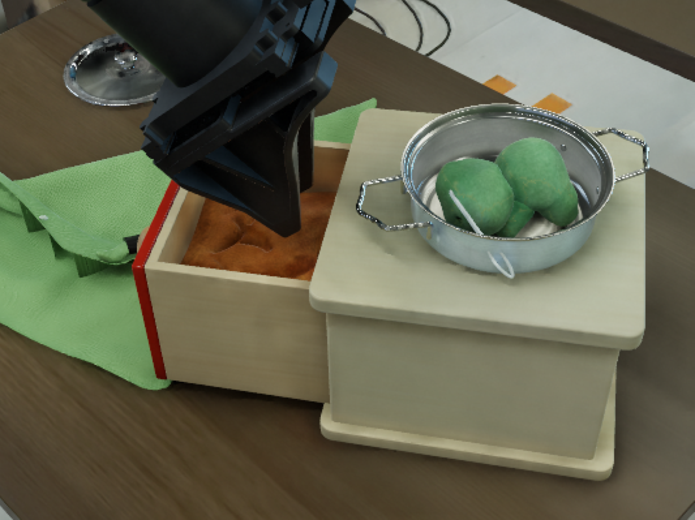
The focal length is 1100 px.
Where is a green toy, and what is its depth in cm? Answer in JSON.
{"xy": [548, 187], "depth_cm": 51.5}
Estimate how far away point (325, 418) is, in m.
0.584
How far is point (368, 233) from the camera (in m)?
0.537
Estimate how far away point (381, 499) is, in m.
0.558
